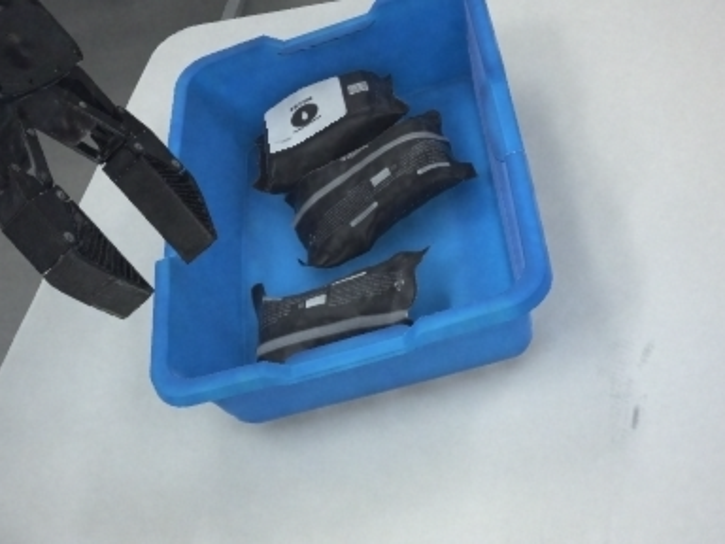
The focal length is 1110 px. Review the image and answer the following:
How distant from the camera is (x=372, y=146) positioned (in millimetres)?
775

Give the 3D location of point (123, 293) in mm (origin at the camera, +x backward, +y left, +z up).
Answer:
(-539, 116, -11)

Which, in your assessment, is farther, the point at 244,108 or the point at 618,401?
the point at 244,108

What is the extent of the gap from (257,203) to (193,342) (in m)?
0.175

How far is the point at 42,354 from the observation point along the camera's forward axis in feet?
2.653

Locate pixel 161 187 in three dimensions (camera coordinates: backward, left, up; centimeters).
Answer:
(-59.5, 10.8, 4.5)

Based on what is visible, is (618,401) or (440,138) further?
(440,138)

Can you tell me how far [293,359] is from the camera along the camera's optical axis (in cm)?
62.6

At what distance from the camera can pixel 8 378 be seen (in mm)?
804

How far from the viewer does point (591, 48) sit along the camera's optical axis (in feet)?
2.675

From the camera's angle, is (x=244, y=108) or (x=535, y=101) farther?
(x=244, y=108)

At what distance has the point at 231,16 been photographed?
2.391 metres

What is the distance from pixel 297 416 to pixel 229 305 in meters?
0.101

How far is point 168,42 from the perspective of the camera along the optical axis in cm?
102.0

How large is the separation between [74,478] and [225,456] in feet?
0.354

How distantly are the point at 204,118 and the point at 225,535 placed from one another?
0.323 m

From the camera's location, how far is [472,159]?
0.780m
